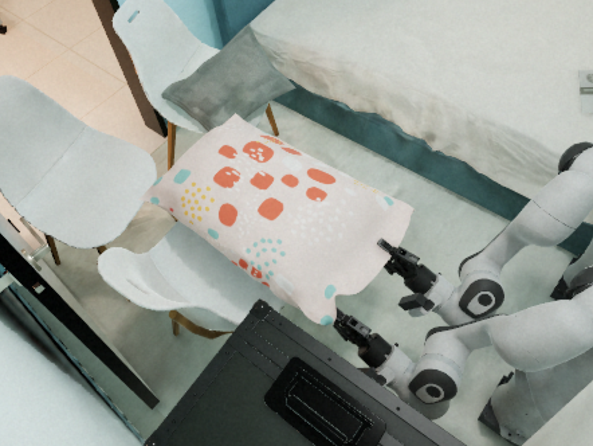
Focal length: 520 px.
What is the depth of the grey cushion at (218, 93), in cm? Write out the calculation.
Real size ≈ 36.2 cm
Endpoints: (190, 115), (268, 58)
Size in pixels = sqrt((268 - 190)^2 + (115 - 58)^2) = 97 px
Depth = focal length * real size / size in pixels = 520 * 36.2 / 97 = 194.1 cm
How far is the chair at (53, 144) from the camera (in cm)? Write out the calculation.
Real size ≈ 68.3 cm
Endpoints: (0, 76), (121, 233)
Size in pixels = sqrt((121 - 0)^2 + (233 - 76)^2) = 198 px
Depth = focal length * real size / size in pixels = 520 * 68.3 / 198 = 179.4 cm
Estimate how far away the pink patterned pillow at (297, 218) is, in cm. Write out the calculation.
Real size ≈ 63.7 cm
Endpoints: (193, 145), (376, 274)
Size in pixels = sqrt((376 - 193)^2 + (274 - 145)^2) = 224 px
Depth = focal length * real size / size in pixels = 520 * 63.7 / 224 = 147.9 cm
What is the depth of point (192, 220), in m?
1.46
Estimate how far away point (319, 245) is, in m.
1.32
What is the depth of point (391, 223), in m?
1.42
